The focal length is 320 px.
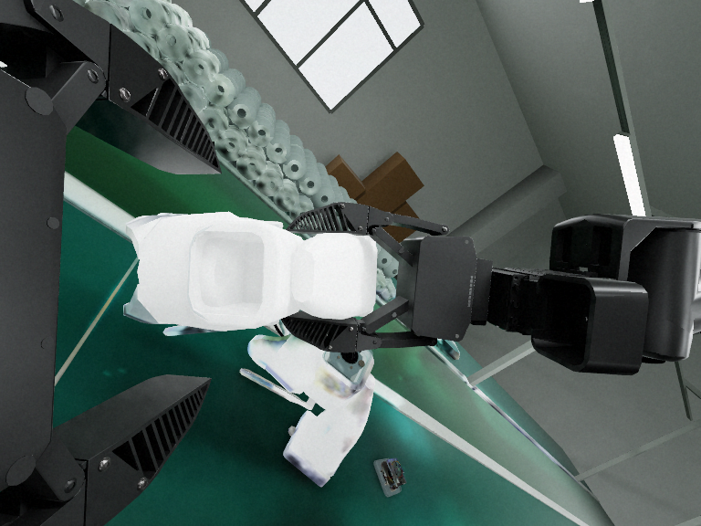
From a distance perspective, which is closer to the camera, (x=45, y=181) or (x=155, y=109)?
(x=45, y=181)

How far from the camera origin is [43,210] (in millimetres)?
65

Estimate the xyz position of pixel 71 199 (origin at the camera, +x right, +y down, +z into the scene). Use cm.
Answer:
(-31.6, -7.2, 36.7)

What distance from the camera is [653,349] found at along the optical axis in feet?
0.888

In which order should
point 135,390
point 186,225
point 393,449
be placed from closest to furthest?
point 135,390 < point 186,225 < point 393,449

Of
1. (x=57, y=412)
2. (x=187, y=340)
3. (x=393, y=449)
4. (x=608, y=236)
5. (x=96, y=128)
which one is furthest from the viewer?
(x=393, y=449)

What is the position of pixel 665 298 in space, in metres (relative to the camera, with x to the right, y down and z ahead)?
(0.258, 0.029, 0.265)

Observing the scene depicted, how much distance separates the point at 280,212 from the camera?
0.900 meters

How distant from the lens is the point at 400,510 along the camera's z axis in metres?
0.505

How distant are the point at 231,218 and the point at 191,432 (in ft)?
0.738

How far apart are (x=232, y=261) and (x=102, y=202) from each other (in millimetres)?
296

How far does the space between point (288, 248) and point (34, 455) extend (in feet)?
0.474

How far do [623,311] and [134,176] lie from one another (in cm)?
59.0

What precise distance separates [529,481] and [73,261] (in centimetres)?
167.3

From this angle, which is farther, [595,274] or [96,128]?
[595,274]

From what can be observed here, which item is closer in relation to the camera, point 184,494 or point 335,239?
point 335,239

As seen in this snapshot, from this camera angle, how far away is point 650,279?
268 mm

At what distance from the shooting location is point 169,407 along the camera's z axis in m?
0.123

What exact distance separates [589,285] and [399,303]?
0.428ft

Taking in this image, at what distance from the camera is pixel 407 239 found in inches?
11.10

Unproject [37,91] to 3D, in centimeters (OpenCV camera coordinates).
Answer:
(-6.1, -3.3, 6.3)

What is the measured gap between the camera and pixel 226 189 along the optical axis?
0.728 metres

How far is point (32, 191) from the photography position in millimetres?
63
